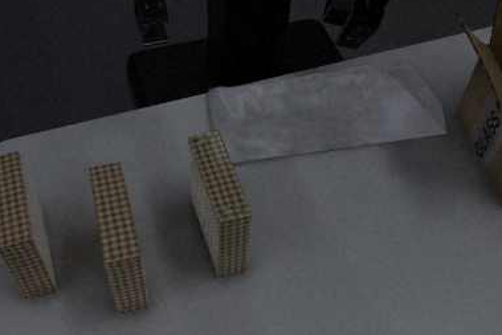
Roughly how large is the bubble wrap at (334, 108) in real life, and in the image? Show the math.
True span ≈ 27.1 cm
Edge pixels: (212, 126), (434, 94)
Span in pixels = √((434 − 212)² + (126 − 94)²) = 224 px
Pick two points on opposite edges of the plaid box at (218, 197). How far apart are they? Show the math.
True span ≈ 14.0 cm
Edge pixels: (197, 135), (244, 272)
Span in pixels = √((244 − 197)² + (272 − 135)²) = 145 px
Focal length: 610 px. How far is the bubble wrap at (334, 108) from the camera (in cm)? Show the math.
Distance from the camera = focal length × true span / span in pixels = 610 × 27.1 / 224 = 73.8 cm
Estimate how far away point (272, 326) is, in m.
0.560
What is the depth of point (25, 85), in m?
1.927
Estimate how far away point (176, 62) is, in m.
1.628
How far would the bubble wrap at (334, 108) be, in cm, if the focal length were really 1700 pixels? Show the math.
Distance from the camera = focal length × true span / span in pixels = 1700 × 27.1 / 224 = 205.7 cm
